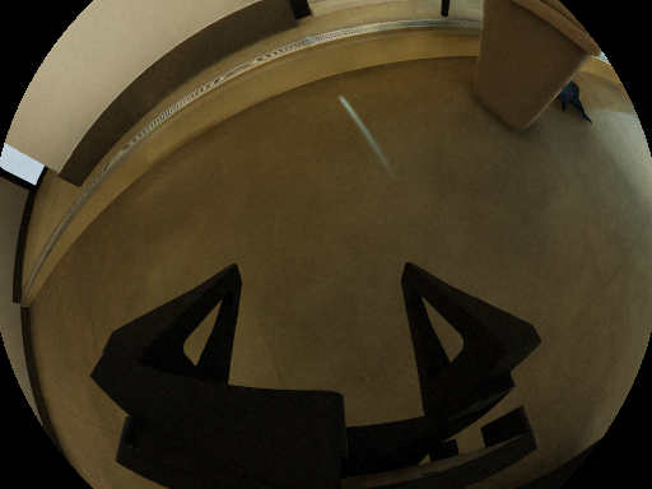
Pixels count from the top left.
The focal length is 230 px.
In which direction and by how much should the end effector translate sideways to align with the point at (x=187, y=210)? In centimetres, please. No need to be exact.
26 cm left
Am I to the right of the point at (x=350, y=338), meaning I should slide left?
No
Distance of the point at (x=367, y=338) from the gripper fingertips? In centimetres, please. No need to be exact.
Roughly 20 cm
